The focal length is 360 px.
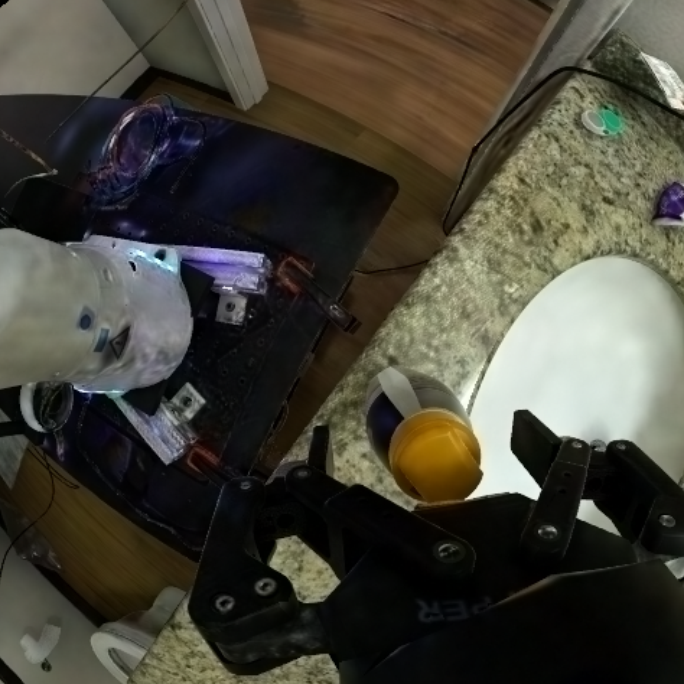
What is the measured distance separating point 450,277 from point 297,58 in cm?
155.8

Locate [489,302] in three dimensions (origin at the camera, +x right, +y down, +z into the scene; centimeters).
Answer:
(13.3, -3.8, 30.4)

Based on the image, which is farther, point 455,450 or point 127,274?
point 127,274

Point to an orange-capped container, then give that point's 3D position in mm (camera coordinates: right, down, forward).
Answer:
[400,390], at (27, 22, 162)

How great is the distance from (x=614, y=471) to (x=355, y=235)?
0.385 metres

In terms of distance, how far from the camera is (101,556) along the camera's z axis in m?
1.146

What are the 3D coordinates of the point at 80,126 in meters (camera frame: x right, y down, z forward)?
(-0.484, -0.423, 0.460)

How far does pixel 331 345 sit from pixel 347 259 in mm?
736

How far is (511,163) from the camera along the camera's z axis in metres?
0.311

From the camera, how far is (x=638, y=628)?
0.070 feet

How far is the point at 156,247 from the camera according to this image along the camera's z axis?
0.363 m

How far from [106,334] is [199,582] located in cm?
24.6

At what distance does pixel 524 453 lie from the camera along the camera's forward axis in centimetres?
13.8

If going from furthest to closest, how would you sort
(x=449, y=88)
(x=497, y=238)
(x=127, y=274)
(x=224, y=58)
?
(x=449, y=88) > (x=224, y=58) > (x=497, y=238) > (x=127, y=274)

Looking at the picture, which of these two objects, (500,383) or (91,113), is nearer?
(500,383)

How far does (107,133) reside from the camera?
1.494 feet

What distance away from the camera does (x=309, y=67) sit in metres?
1.235

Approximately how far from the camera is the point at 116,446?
0.427 metres

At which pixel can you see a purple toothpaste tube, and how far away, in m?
[673, 208], 0.285 m
